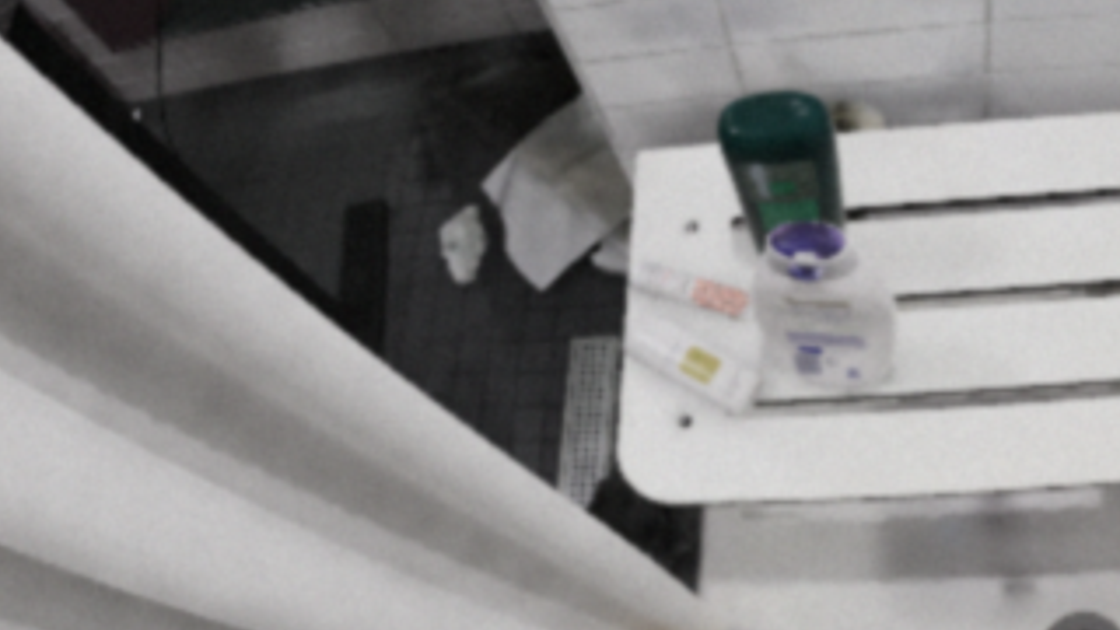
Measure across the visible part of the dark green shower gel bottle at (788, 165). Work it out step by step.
Real size: about 8.3 cm
Opposite edges: (731, 180), (839, 153)
Apparent size = sqrt((839 - 731)^2 + (180 - 153)^2) = 111 px
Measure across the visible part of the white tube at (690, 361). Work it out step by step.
Real size: about 12.4 cm
Opposite edges: (630, 328), (755, 398)
Apparent size = sqrt((755 - 630)^2 + (398 - 328)^2) = 143 px
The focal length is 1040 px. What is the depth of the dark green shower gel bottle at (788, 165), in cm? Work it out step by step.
Distance from the camera = focal length * real size / apparent size = 1040 * 8.3 / 111 = 77.8 cm
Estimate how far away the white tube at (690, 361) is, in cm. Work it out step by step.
Distance from the camera = focal length * real size / apparent size = 1040 * 12.4 / 143 = 90.2 cm
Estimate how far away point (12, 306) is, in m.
0.33
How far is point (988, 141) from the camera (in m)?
0.91
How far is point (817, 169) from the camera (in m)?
0.73
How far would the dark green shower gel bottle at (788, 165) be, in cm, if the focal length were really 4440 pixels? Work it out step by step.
Distance from the camera = focal length * real size / apparent size = 4440 * 8.3 / 111 = 332.0 cm
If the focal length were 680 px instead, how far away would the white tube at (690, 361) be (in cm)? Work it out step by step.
Distance from the camera = focal length * real size / apparent size = 680 * 12.4 / 143 = 59.0 cm
